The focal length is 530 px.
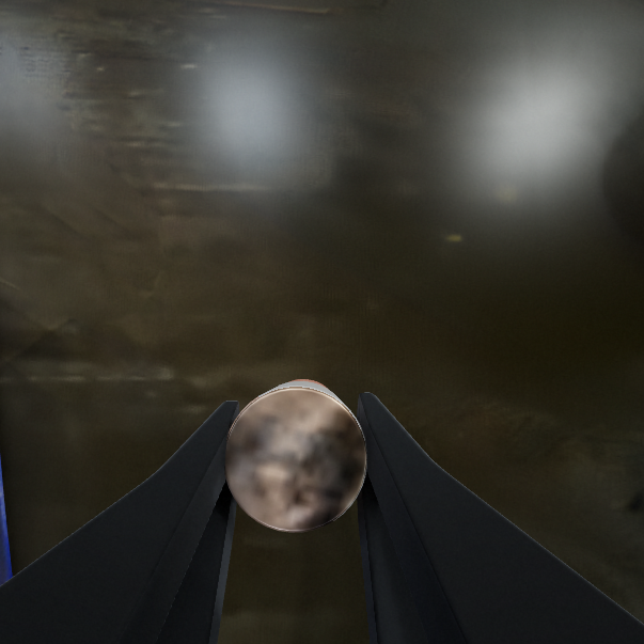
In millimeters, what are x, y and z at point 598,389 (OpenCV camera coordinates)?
(137, 33, 259)

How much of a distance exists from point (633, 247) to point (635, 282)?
0.018m

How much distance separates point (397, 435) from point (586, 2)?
29.9 centimetres

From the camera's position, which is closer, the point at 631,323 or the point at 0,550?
the point at 0,550

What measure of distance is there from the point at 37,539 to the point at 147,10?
0.861ft

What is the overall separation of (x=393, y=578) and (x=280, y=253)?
0.616 ft

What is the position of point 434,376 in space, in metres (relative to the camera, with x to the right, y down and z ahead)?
(0.055, 0.027, 0.256)

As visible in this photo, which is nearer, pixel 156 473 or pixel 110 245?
pixel 156 473

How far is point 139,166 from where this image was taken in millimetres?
260

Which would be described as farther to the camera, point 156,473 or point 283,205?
point 283,205

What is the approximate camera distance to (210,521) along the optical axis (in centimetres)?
9.9

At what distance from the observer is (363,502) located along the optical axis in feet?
0.326

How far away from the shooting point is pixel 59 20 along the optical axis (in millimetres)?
265

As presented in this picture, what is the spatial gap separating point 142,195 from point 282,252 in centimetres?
7.4

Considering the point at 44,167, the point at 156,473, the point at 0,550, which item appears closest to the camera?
the point at 156,473

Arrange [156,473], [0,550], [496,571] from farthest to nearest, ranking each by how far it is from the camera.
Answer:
[0,550]
[156,473]
[496,571]

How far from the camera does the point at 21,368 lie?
248mm

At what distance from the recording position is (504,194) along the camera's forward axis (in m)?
0.267

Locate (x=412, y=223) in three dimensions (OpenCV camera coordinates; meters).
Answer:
(0.046, -0.049, 0.263)

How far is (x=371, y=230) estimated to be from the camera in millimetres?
262

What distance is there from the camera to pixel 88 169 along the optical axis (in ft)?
0.849

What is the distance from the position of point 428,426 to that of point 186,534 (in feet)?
0.650

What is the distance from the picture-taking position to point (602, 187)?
26.9 cm
